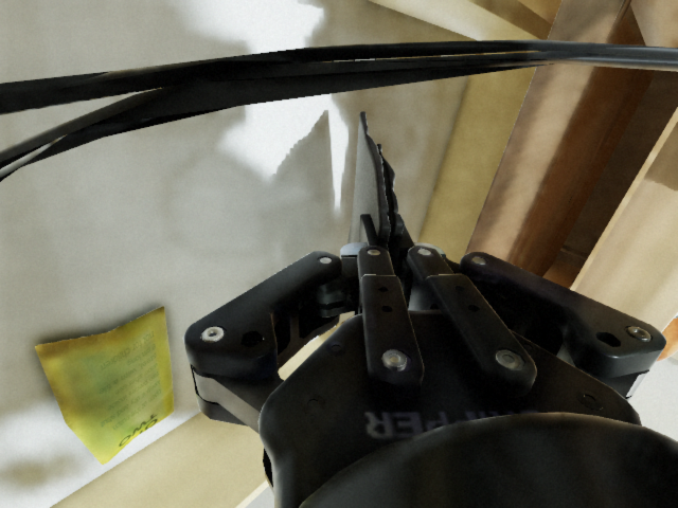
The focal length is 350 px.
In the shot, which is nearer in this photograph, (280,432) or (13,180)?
(280,432)

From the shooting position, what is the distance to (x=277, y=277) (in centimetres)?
11.0

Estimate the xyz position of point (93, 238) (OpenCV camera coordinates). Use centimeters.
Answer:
(-11.9, -0.7, 16.8)

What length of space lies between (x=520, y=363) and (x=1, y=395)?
0.751 ft

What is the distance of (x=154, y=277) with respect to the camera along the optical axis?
202 millimetres

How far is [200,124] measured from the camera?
18.2 cm

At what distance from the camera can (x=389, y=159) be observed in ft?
1.083

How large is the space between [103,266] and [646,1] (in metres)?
0.355

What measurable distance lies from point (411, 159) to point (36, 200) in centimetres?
30.6

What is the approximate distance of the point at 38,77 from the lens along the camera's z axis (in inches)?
5.07

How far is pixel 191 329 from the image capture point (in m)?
0.088

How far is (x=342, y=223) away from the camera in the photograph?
0.321 m

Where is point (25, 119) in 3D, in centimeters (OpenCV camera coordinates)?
(-11.9, -5.1, 13.1)

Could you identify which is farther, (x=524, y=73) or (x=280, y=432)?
(x=524, y=73)

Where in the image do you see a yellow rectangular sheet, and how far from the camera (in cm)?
(135, 362), 20.6 cm

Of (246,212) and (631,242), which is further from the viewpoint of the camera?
(246,212)

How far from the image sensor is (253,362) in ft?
0.268

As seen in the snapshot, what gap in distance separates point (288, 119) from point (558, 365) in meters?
0.198
